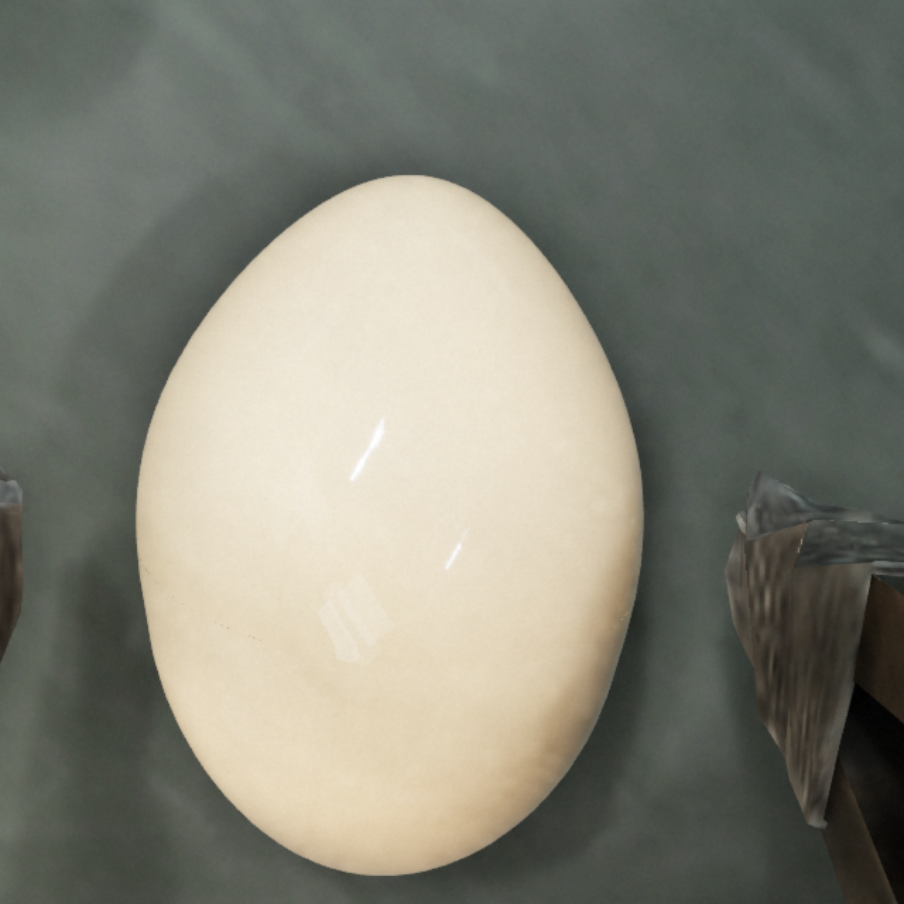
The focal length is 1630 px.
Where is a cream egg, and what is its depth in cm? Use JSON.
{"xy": [421, 497], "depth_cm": 12.2}
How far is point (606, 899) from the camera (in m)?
0.18
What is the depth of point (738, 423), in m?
0.17
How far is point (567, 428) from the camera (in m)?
0.13
